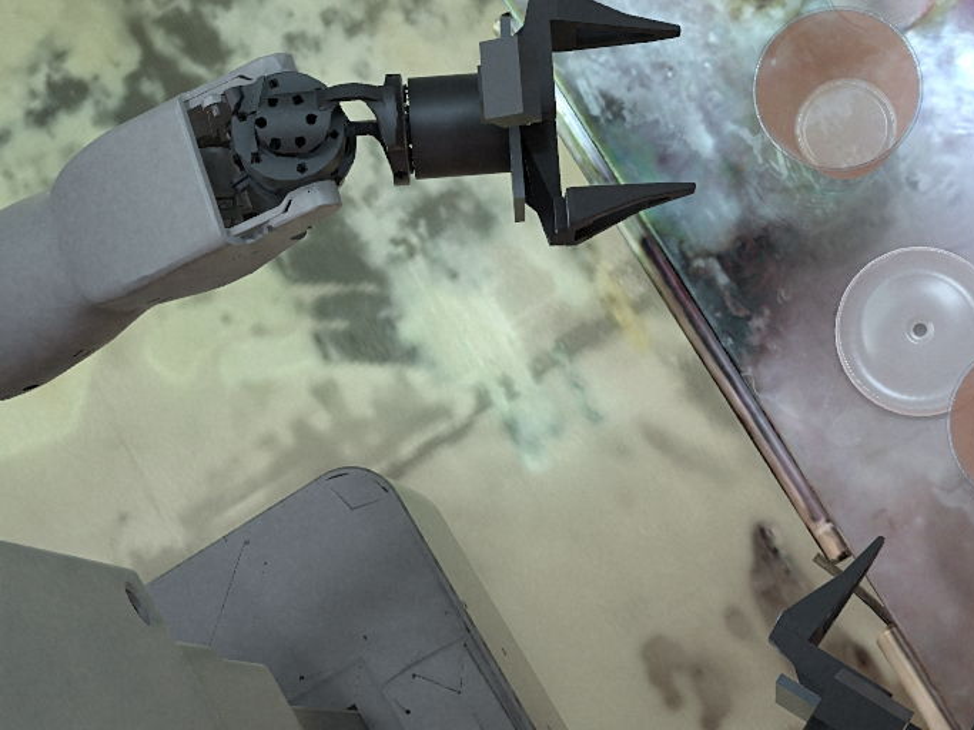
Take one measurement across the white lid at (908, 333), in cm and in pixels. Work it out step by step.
Physical span ≈ 9.8 cm
Opposite edges: (860, 391), (969, 262)
Span in pixels = √((969 - 860)² + (391 - 262)²) = 169 px
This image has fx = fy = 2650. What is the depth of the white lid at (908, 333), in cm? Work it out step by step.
Depth = focal length · physical span / span in pixels = 2650 · 9.8 / 169 = 153.7 cm
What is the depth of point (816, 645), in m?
1.434
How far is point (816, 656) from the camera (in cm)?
138.1
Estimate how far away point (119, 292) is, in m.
1.499
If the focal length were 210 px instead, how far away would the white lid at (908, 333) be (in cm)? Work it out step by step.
Depth = focal length · physical span / span in pixels = 210 · 9.8 / 169 = 12.2 cm
